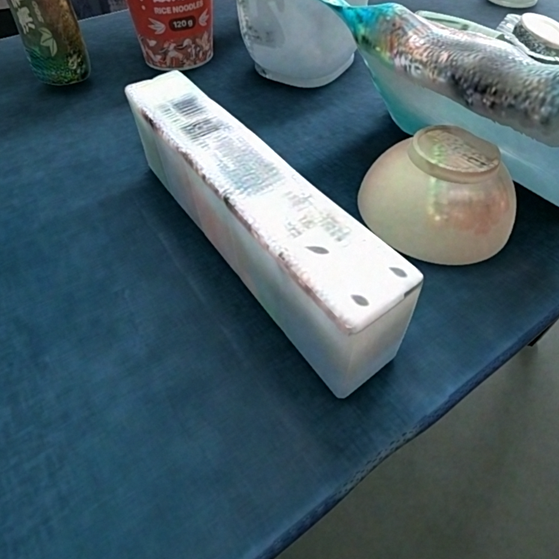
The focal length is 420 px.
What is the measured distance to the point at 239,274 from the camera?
0.914ft

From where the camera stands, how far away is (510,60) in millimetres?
246

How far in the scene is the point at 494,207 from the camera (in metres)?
0.278

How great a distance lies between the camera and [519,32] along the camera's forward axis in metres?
0.487

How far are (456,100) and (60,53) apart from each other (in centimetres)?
39.0

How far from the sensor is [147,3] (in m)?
0.445

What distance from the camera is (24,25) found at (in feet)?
1.340

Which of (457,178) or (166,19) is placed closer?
(457,178)

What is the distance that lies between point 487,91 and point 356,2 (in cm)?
27.3

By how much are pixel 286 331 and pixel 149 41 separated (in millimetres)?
409

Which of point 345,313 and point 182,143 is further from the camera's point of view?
point 182,143

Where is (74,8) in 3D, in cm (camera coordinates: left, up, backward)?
(40.7, 53.3, -83.4)

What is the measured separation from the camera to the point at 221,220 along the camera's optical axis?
0.252m

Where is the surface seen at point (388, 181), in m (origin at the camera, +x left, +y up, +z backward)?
(-0.076, 0.069, -0.300)

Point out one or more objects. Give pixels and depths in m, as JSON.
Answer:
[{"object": "beige bowl", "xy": [406, 196], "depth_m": 0.288}, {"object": "white long box", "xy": [323, 265], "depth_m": 0.193}]

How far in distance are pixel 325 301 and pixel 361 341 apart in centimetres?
2.4

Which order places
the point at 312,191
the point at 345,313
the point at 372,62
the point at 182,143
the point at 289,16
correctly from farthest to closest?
the point at 289,16, the point at 372,62, the point at 182,143, the point at 312,191, the point at 345,313

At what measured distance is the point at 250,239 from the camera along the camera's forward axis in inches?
8.74
